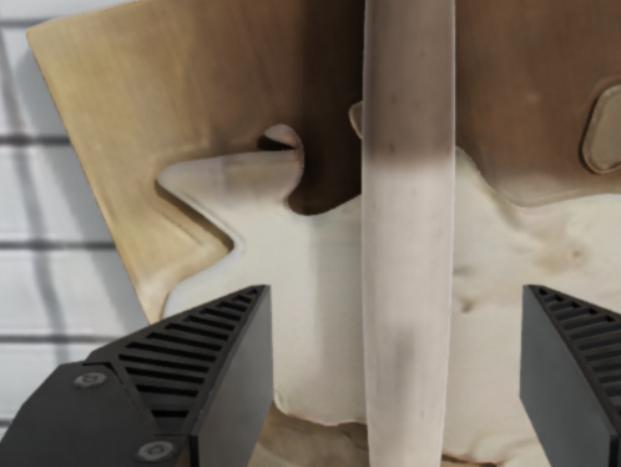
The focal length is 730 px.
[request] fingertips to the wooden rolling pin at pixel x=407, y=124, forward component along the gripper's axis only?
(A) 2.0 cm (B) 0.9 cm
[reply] A
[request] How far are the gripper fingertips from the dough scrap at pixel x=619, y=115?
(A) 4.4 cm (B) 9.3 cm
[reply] B
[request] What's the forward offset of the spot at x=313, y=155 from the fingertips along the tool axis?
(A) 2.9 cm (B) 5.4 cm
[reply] B
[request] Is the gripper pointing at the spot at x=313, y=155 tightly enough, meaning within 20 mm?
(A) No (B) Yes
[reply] A
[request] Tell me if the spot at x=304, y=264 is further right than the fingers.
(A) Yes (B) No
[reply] B
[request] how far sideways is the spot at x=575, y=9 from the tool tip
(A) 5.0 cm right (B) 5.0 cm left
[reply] A
